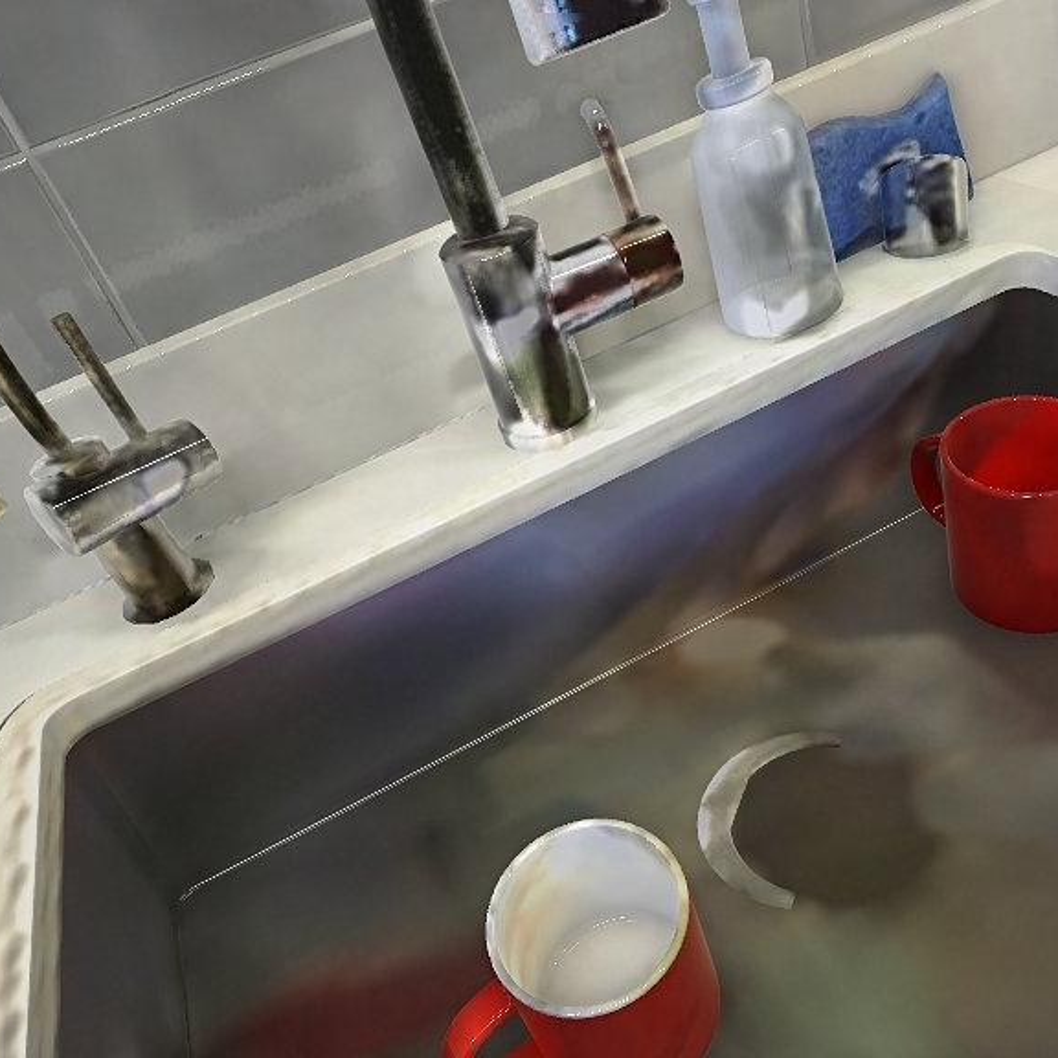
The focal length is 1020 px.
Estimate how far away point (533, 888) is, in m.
0.44
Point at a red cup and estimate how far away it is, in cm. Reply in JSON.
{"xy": [619, 902], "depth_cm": 47.3}
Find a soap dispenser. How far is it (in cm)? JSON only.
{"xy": [772, 164], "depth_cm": 51.1}
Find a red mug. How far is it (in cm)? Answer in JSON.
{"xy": [1011, 544], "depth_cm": 51.8}
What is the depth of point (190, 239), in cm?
50.1
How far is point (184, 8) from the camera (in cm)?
45.5
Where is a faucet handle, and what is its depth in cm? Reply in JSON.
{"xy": [643, 248], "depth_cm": 51.1}
